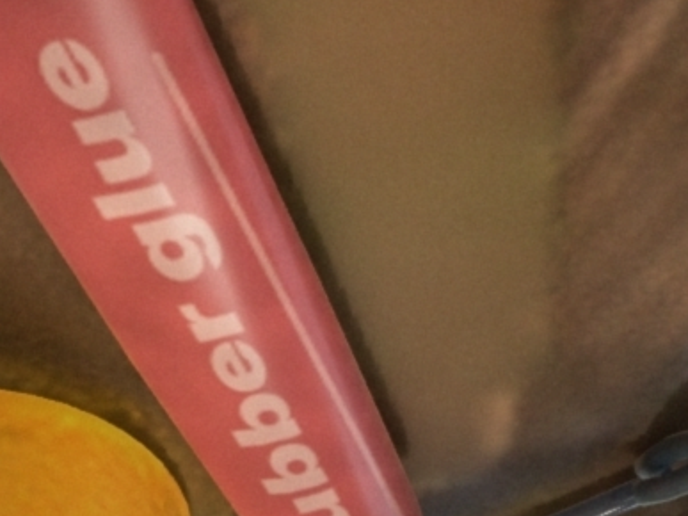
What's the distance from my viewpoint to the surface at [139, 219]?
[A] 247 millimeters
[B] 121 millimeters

[B] 121 millimeters

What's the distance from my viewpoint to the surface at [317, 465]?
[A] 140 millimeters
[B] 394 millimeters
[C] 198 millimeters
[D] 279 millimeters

[A] 140 millimeters

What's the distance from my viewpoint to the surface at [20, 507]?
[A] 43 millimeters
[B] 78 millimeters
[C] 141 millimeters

[C] 141 millimeters

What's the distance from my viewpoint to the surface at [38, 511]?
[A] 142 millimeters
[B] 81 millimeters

[A] 142 millimeters

